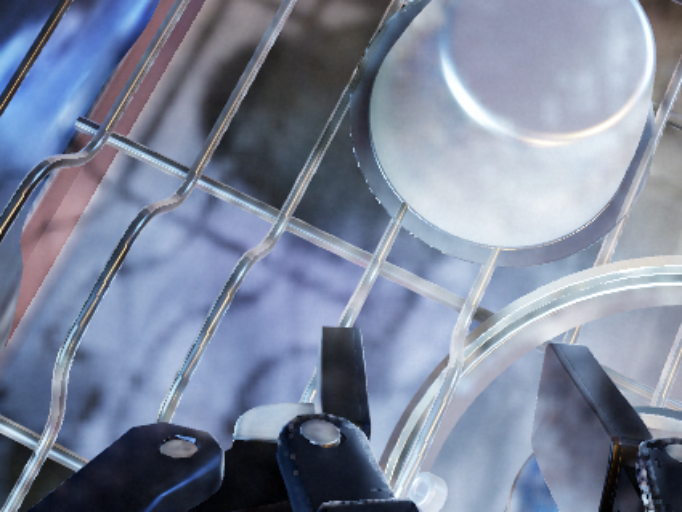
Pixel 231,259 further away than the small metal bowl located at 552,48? yes
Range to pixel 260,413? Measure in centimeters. 13.9 cm
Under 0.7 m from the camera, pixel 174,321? yes
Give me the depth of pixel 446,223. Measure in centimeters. 27.9 cm
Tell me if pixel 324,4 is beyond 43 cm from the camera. no
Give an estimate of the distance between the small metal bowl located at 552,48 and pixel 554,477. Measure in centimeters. 12.5 cm
